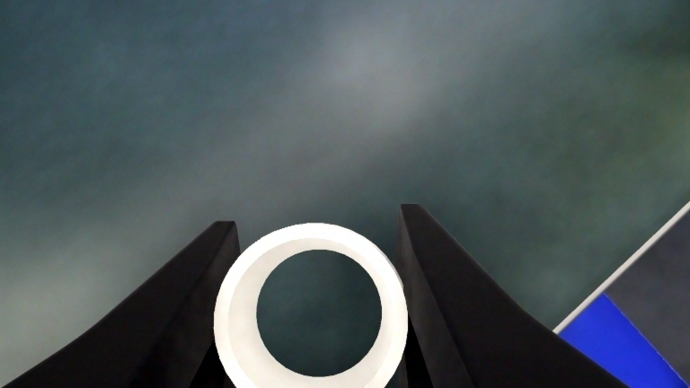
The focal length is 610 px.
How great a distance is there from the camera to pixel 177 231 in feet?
0.428

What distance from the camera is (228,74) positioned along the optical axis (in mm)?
135

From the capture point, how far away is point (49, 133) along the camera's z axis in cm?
13.2

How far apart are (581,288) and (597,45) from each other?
5.4 centimetres

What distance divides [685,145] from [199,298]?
11.7 cm

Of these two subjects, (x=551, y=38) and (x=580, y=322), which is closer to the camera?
(x=551, y=38)

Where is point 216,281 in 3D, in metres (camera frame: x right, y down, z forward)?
(-0.015, 0.010, 0.073)

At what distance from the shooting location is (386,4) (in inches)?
5.43

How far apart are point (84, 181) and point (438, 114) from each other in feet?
0.255

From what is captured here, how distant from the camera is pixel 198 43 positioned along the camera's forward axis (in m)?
0.136

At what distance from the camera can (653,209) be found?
0.438ft

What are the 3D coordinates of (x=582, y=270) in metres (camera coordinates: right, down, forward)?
(0.051, 0.016, 0.131)

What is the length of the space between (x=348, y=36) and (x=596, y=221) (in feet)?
0.222

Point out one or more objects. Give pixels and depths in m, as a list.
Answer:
- white hollow cylinder (243, 279): 0.074 m

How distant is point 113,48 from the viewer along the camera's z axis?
0.443 feet

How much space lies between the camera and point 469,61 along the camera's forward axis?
137 millimetres

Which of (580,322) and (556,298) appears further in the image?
(580,322)

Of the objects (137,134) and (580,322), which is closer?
(137,134)
